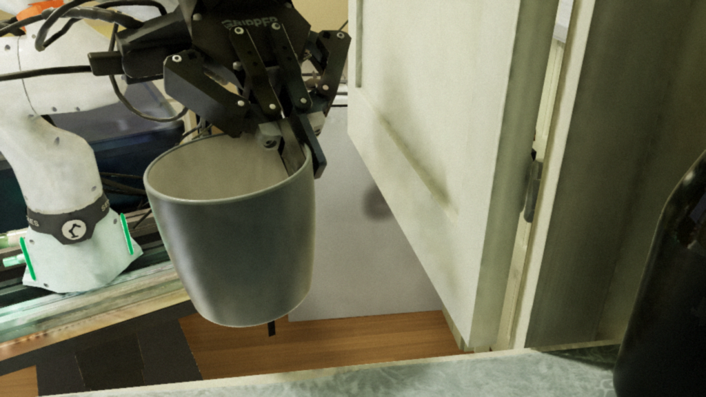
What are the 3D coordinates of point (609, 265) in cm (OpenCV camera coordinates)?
(14.8, 3.9, 31.8)

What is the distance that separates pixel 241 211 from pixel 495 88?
0.496 ft

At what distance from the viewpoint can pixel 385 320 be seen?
2233mm

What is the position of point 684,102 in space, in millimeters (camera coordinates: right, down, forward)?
(167, -48, 278)

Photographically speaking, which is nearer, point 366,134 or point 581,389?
point 581,389

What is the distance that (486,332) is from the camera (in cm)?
36.8

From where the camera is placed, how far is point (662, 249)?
0.840 feet

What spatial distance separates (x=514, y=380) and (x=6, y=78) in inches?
15.69

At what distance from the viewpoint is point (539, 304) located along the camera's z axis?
325mm

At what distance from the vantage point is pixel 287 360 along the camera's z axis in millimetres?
2043

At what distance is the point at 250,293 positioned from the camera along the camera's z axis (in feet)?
1.058

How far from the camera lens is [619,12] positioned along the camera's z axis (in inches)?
9.72

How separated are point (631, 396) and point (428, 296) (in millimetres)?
1984

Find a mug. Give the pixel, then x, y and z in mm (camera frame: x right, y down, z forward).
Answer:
(229, 244), at (-67, 25, 300)

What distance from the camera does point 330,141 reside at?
1.858 metres

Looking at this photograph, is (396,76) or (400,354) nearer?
(396,76)

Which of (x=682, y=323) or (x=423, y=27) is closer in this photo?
(x=682, y=323)

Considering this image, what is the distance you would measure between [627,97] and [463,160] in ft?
0.391
